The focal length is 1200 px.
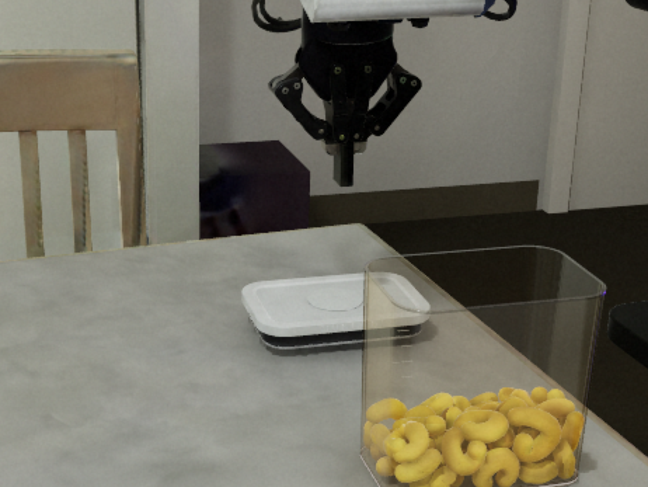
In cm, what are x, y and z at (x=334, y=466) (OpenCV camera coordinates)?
(0.8, 16.4, 88.3)

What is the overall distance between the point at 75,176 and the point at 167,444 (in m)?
0.743

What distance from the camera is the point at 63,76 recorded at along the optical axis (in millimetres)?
1550

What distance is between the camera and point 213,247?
129.4 centimetres

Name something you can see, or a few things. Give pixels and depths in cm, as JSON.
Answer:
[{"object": "clear container", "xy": [456, 333], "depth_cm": 78.6}, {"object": "white lid", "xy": [310, 317], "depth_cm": 105.4}, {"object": "chair", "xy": [96, 101], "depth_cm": 156.1}]

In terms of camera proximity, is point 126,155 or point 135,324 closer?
point 135,324

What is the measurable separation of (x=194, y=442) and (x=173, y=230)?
1.901 m

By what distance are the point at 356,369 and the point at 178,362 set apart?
0.153 meters

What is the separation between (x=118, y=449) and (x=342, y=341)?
245mm

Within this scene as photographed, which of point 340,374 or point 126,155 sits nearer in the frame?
point 340,374

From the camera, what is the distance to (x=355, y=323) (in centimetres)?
104.7

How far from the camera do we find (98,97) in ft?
5.121

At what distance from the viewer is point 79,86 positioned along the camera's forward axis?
5.102 feet

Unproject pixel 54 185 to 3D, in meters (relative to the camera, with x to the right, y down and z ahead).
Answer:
(-0.601, -0.128, 2.655)

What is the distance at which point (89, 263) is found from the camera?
4.070 ft

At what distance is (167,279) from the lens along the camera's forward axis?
120.5 centimetres

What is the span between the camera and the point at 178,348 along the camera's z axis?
1058mm

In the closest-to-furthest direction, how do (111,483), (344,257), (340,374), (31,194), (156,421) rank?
(111,483) < (156,421) < (340,374) < (344,257) < (31,194)
